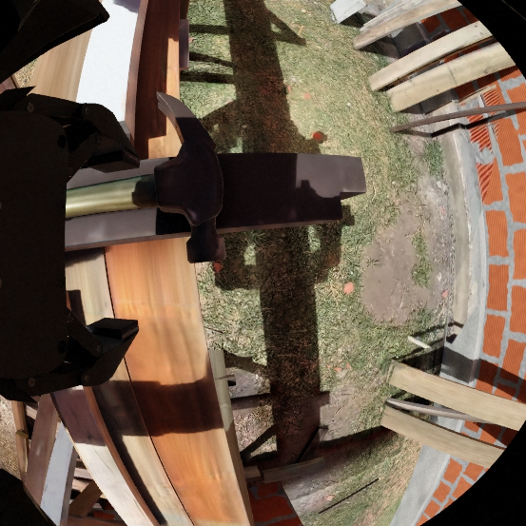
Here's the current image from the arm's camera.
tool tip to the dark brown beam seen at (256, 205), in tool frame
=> 77 mm right; 32 mm up; 62 mm forward.
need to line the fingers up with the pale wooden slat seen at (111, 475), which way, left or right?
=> Left.
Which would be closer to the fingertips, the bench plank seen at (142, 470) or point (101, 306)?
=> Point (101, 306).
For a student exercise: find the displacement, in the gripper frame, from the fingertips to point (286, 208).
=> 103 mm right; 31 mm up; 71 mm forward.
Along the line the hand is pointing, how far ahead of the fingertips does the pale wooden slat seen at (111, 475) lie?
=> 41 mm.
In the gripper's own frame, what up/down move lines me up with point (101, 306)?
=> 66 mm down.
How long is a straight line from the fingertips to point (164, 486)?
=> 365 mm.
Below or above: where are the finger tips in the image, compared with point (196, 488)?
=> Above.
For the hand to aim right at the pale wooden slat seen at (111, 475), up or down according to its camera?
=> Down.
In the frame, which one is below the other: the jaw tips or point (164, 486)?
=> Point (164, 486).
